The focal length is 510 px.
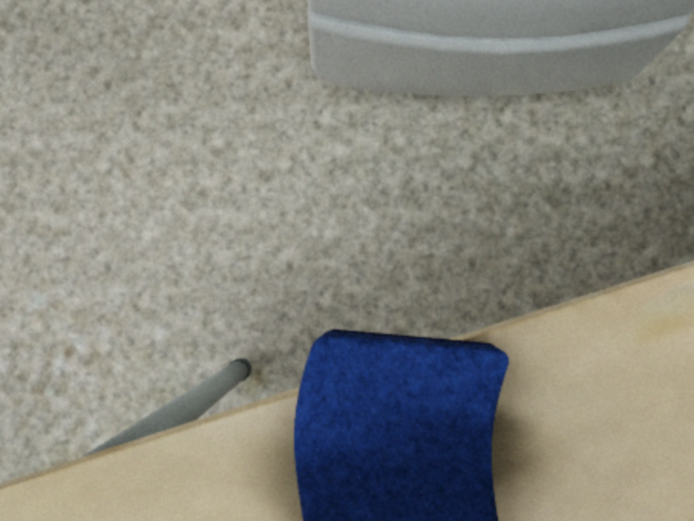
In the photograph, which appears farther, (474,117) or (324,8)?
(474,117)

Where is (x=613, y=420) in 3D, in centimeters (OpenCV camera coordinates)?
(9.8, 5.9, 18.0)

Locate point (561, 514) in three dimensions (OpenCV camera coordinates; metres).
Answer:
(0.079, 0.093, 0.181)

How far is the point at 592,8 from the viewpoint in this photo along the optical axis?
0.43 metres

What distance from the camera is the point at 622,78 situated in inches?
22.57

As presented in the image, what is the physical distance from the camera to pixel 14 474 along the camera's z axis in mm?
669

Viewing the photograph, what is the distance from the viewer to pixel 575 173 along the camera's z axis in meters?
0.62

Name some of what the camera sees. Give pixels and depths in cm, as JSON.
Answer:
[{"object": "blue sponge", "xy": [389, 469], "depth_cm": 16.5}]

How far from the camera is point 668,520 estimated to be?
0.18m

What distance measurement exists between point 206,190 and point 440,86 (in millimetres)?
314

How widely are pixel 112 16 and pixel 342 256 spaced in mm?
421

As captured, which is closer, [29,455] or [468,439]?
[468,439]

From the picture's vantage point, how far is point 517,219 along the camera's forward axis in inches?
24.75

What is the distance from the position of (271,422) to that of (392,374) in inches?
2.13

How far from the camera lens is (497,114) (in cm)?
63.6

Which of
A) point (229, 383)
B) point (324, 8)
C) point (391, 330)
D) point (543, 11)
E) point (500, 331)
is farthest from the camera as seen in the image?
point (391, 330)

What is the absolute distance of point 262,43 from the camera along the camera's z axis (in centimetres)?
66.4

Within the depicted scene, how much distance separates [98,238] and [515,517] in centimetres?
62.7
